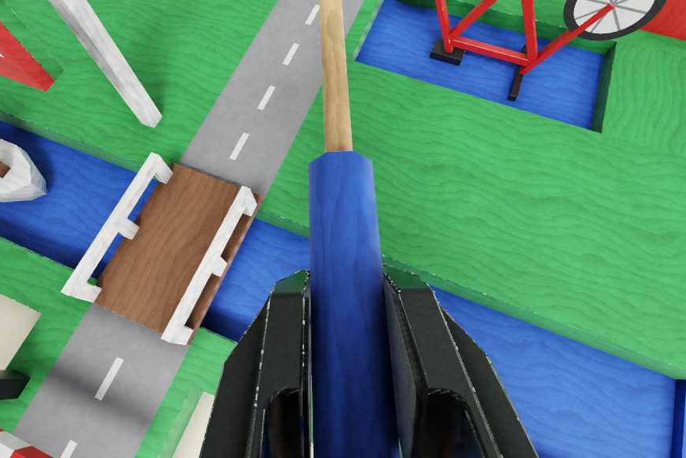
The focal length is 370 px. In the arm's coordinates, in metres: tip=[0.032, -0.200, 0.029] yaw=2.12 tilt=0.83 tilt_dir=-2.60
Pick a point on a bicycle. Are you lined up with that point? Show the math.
Bicycle: pixel (591, 21)
Spot straight below the gripper: (334, 318)
Offset right in the image: about 0.151 m
Offset up in the image: about 0.151 m
Image right, in the arm's axes = (cos(yaw), sin(yaw)) = (cos(2.12), sin(2.12)) = (-0.522, 0.853)
Image up, in the arm's axes = (-sin(yaw), cos(yaw)) = (-0.853, -0.522)
Move = offset right * image right + offset up * image up = 0.151 * (-0.522, 0.853) + 0.151 * (-0.853, -0.522) = (-0.208, 0.050) m
Goal = tip + move = (0.032, -0.200) + (-0.208, 0.050) = (-0.176, -0.150) m
Distance to move = sqrt((-0.208)^2 + 0.050^2) = 0.214 m
Lined up (within 0.02 m)? 0.214 >= 0.02, so no
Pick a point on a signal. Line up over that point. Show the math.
Signal: pixel (6, 49)
Spot straight below the gripper: (334, 318)
Offset right in the image: about -0.113 m
Offset up in the image: about 0.080 m
Image right, in the arm's axes = (cos(yaw), sin(yaw)) = (cos(2.12), sin(2.12)) = (-0.522, 0.853)
Image up, in the arm's axes = (-sin(yaw), cos(yaw)) = (-0.853, -0.522)
Move = offset right * image right + offset up * image up = -0.113 * (-0.522, 0.853) + 0.080 * (-0.853, -0.522) = (-0.009, -0.138) m
Goal = tip + move = (0.032, -0.200) + (-0.009, -0.138) = (0.023, -0.338) m
Distance to move = sqrt((-0.009)^2 + (-0.138)^2) = 0.138 m
Lined up already (within 0.02 m)? 0.138 >= 0.02, so no
